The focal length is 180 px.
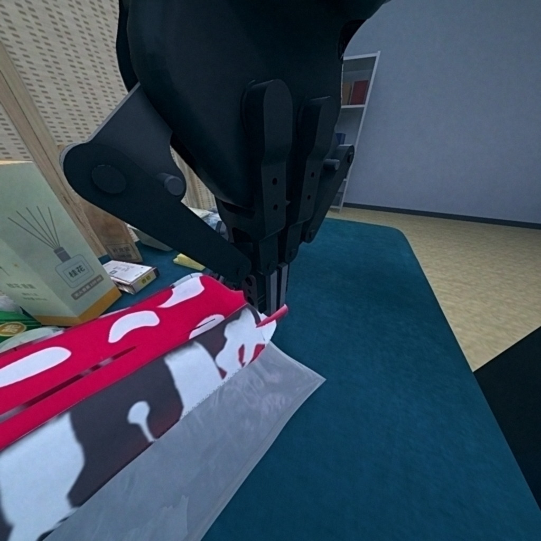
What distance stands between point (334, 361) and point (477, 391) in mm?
158

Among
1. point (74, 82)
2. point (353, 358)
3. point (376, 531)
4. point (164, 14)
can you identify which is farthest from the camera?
point (74, 82)

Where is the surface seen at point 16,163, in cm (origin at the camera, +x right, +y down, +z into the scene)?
(-26.8, -11.3, 18.5)

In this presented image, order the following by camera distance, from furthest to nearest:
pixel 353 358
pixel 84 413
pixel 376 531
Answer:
pixel 353 358, pixel 376 531, pixel 84 413

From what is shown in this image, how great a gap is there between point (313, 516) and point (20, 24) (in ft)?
3.745

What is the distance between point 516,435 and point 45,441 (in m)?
0.550

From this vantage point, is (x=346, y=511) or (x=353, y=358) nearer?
(x=346, y=511)

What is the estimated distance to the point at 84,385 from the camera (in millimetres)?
101

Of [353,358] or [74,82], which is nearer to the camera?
[353,358]

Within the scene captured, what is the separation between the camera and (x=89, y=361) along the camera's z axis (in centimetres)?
11.0

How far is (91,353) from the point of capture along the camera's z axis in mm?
114

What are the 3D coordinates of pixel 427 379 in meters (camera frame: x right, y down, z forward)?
(0.188, 0.131, 0.210)

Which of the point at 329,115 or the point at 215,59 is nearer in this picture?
the point at 215,59

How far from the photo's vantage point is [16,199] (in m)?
0.186

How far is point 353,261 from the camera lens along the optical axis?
16.49 inches

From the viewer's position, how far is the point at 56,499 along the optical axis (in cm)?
8.2

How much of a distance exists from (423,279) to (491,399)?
0.237 metres

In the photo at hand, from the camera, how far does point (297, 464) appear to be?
0.154m

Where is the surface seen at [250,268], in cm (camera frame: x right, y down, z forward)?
(-0.9, -0.1, 7.8)

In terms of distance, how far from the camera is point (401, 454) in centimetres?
15.9

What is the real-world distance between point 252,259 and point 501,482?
27.9 centimetres

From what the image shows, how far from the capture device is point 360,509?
135 millimetres

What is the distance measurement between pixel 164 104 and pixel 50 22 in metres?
1.007
